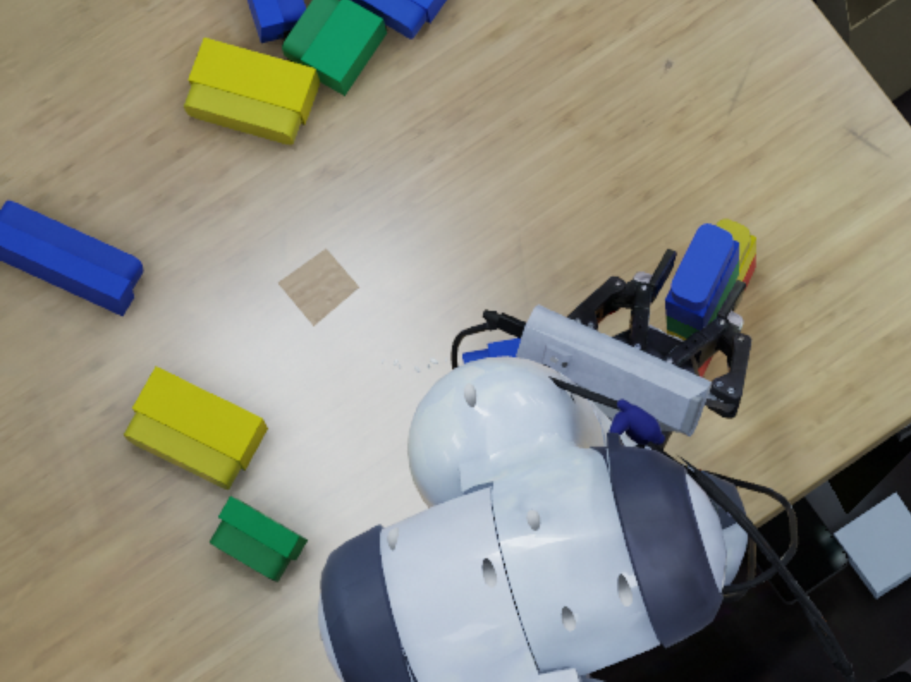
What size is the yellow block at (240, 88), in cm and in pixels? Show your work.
True span ≈ 10.0 cm
Edge pixels: (189, 74), (310, 109)
Apparent span = √((310 - 189)² + (109 - 74)²) = 126 px
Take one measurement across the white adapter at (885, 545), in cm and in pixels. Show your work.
True span ≈ 7.9 cm
Edge pixels: (863, 513), (907, 578)
Apparent span = √((907 - 863)² + (578 - 513)²) = 78 px
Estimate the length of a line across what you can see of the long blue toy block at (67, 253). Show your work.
True span ≈ 4.8 cm
Edge pixels: (53, 285), (78, 230)
Apparent span = √((78 - 53)² + (285 - 230)²) = 60 px
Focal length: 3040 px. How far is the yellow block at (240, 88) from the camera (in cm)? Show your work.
Depth = focal length · true span / apparent span = 3040 · 10.0 / 126 = 241.3 cm
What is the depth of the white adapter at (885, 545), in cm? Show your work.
Depth = focal length · true span / apparent span = 3040 · 7.9 / 78 = 307.9 cm
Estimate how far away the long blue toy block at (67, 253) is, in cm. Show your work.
Depth = focal length · true span / apparent span = 3040 · 4.8 / 60 = 243.2 cm
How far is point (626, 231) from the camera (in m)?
2.392
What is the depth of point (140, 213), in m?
2.417
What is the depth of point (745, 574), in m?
3.102
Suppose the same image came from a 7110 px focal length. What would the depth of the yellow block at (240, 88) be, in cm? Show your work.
Depth = focal length · true span / apparent span = 7110 · 10.0 / 126 = 564.3 cm
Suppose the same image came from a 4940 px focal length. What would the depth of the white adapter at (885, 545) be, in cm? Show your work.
Depth = focal length · true span / apparent span = 4940 · 7.9 / 78 = 500.3 cm
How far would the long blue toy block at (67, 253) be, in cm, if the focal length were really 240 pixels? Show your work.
Depth = focal length · true span / apparent span = 240 · 4.8 / 60 = 19.2 cm
